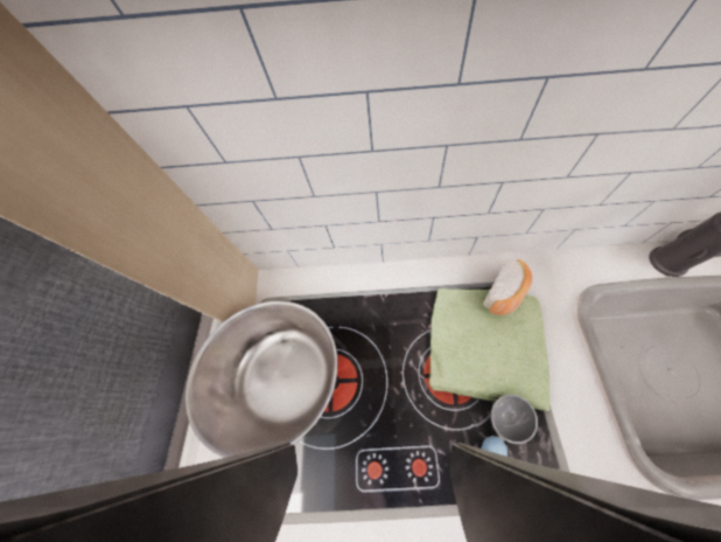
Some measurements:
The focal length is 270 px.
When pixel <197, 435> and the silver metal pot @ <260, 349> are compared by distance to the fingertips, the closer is pixel <197, 435>.
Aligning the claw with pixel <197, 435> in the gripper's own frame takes 13.3 cm to the left and 8.9 cm down.
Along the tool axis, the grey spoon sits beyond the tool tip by 12.7 cm.
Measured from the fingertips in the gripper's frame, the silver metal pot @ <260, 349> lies 12.1 cm to the left, 6.9 cm down and 17.6 cm forward.
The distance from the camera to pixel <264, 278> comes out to 31.1 cm.
